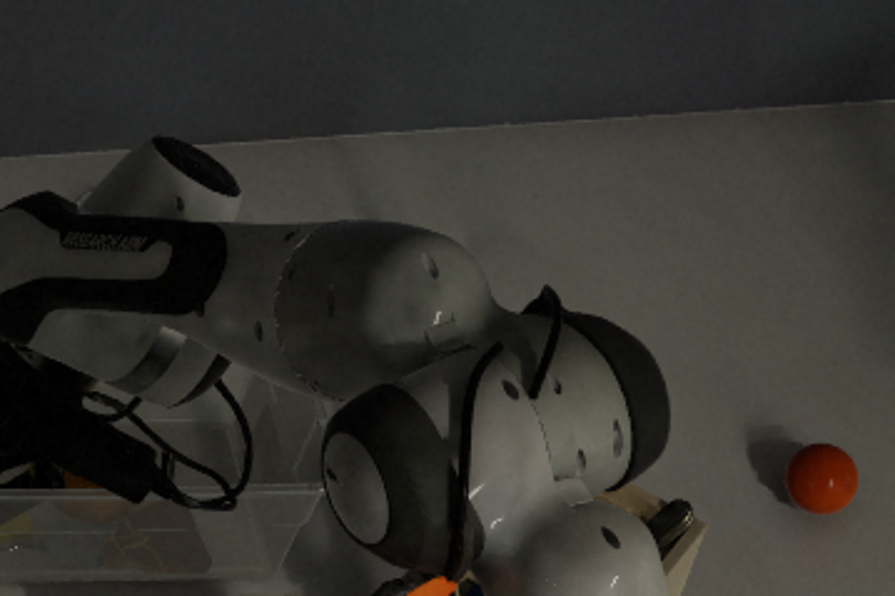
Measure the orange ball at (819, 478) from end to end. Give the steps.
Real size ≈ 5.2 cm
Edge pixels: (785, 478), (857, 478)
Size in pixels = 857 - 785 = 72 px
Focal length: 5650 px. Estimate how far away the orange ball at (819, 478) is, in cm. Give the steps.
Depth = focal length * real size / size in pixels = 5650 * 5.2 / 72 = 408.1 cm
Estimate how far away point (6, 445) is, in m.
3.82
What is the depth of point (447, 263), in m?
3.36
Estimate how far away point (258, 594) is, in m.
3.94
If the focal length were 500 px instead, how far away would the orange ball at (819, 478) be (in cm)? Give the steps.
Depth = focal length * real size / size in pixels = 500 * 5.2 / 72 = 36.1 cm
